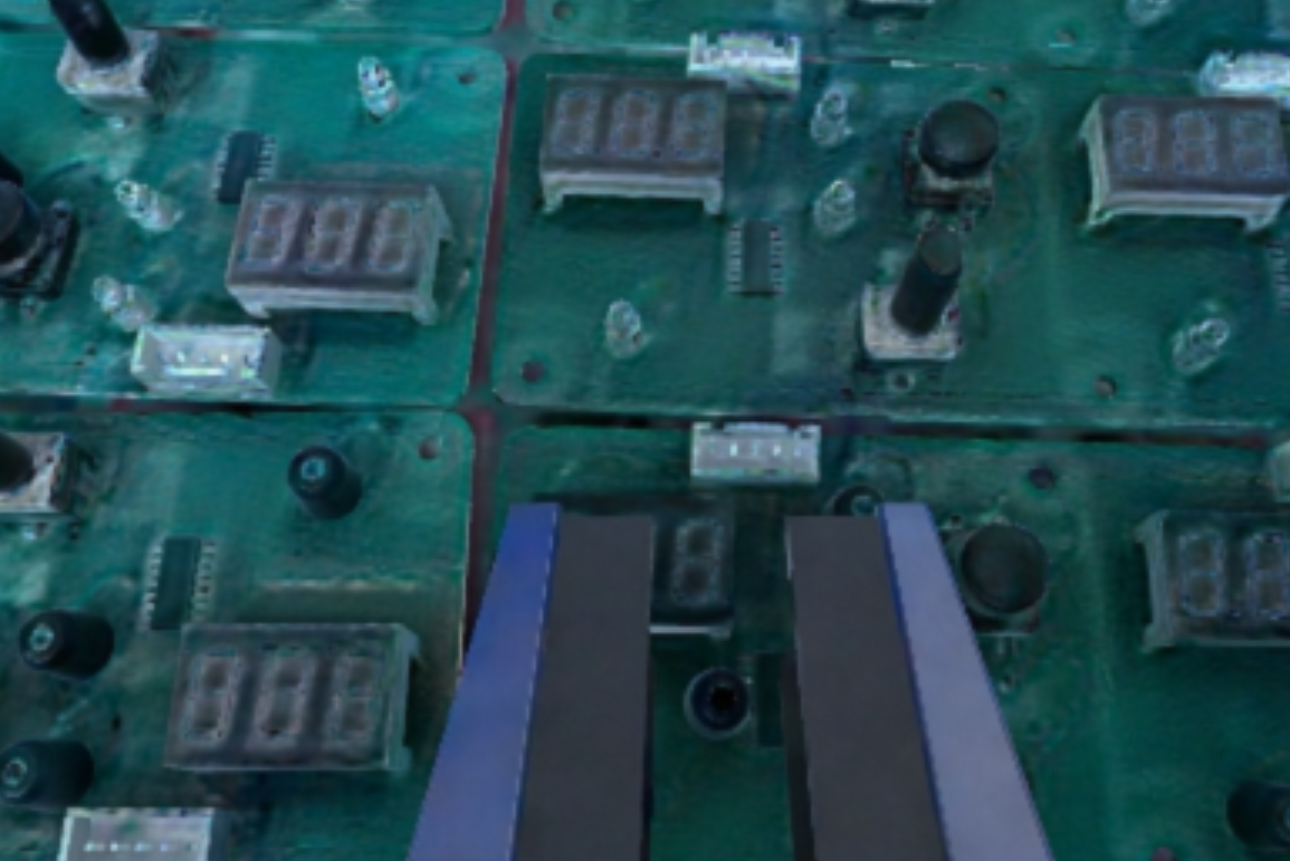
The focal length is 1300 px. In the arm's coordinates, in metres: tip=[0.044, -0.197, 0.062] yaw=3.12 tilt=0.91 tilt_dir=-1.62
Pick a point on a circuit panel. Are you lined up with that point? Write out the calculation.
Circuit panel: pixel (1134, 252)
Spot straight below the gripper: (701, 662)
Gap right in the picture ≈ 0.056 m
Gap up in the picture ≈ 0.051 m
Picture right, in the arm's axes = (cos(yaw), sin(yaw)) = (cos(3.12), sin(3.12)) = (-1.000, 0.022)
Picture up, in the arm's axes = (-sin(yaw), cos(yaw)) = (-0.022, -1.000)
Move = gap right × picture right + gap up × picture up = 0.056 × (-1.000, 0.022) + 0.051 × (-0.022, -1.000) = (-0.057, -0.050) m
Goal = tip + move = (0.044, -0.197) + (-0.057, -0.050) = (-0.013, -0.247) m
Distance to move = √((-0.057)² + (-0.050)²) = 0.076 m
Lined up (within 0.02 m)? 0.076 ≥ 0.02, so no
